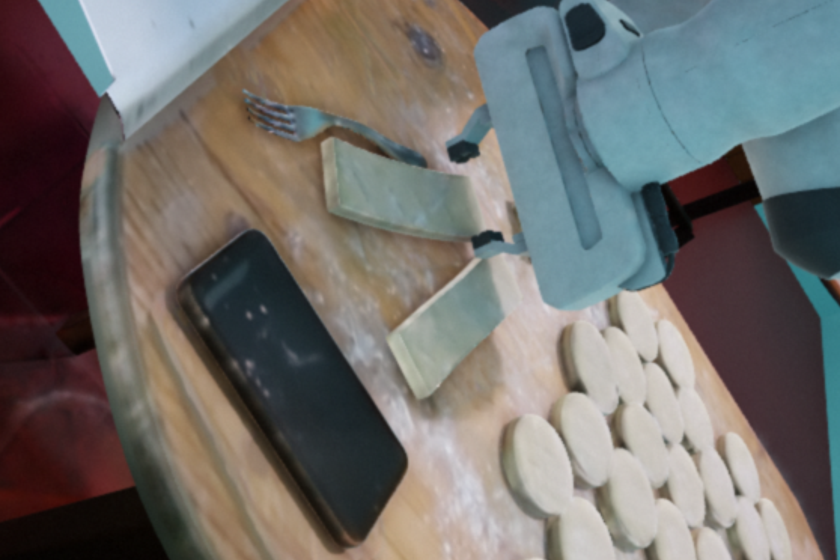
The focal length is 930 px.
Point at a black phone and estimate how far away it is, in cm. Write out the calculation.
Pixel: (255, 360)
Edge pixels: (212, 254), (382, 513)
Apparent span = sqrt((382 - 212)^2 + (513 - 254)^2) = 310 px
True span ≈ 16.3 cm
Depth = focal length * true span / apparent span = 930 * 16.3 / 310 = 48.9 cm
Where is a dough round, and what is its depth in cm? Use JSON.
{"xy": [589, 351], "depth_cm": 74.6}
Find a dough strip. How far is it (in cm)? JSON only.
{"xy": [371, 179], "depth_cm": 59.5}
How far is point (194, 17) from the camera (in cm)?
51.0
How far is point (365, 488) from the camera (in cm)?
48.9
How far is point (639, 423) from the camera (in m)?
0.769
